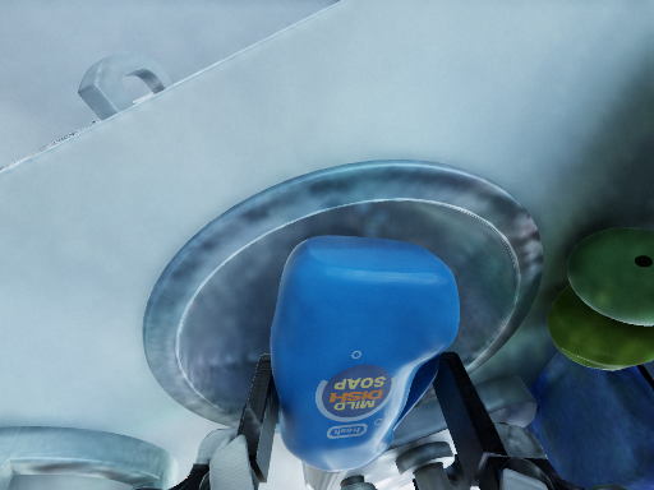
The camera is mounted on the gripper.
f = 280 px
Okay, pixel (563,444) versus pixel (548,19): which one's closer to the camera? pixel (548,19)
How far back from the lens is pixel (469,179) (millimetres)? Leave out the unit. 83
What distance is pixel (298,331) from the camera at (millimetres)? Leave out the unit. 86
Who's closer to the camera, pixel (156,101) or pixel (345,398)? pixel (156,101)
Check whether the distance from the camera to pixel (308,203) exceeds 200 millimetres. no
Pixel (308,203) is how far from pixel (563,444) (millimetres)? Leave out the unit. 202
